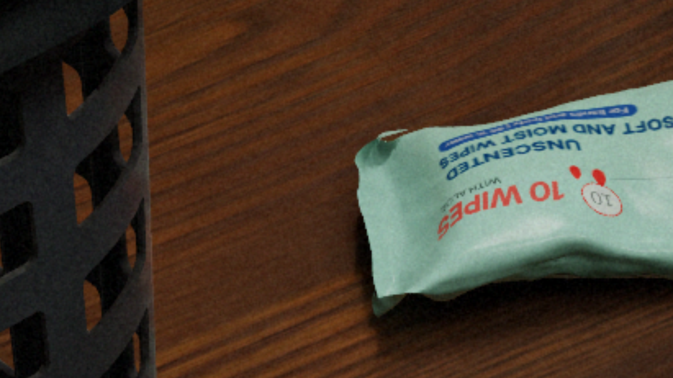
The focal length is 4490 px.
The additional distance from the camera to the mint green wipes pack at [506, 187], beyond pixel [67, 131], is 12.9 inches.
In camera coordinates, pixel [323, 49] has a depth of 45.3 inches.
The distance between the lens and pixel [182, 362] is 41.1 inches.
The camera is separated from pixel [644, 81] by 44.1 inches.
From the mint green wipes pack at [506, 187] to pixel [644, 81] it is 3.6 inches.
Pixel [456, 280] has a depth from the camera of 40.4 inches.
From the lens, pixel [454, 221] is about 40.8 inches away.
